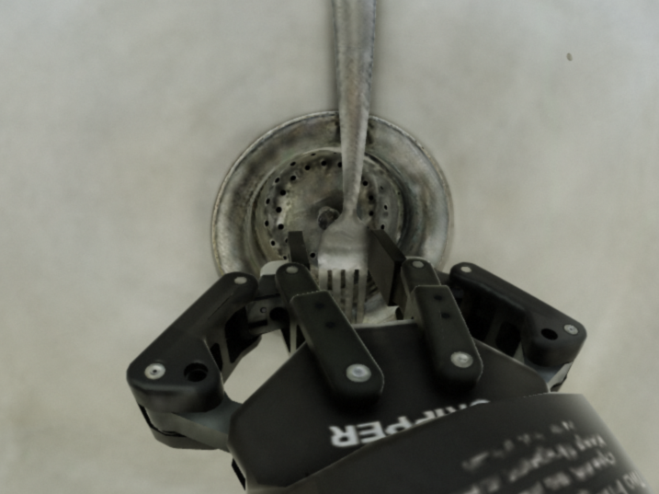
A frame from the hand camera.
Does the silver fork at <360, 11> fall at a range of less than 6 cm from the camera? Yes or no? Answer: no
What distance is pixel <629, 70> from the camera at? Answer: Around 14.3 cm.
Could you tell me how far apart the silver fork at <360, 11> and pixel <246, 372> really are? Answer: Close to 18.6 cm.
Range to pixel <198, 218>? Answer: Its depth is about 14.6 cm.
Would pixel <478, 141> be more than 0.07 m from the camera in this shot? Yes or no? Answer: yes
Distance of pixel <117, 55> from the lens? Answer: It's 11.0 cm away.
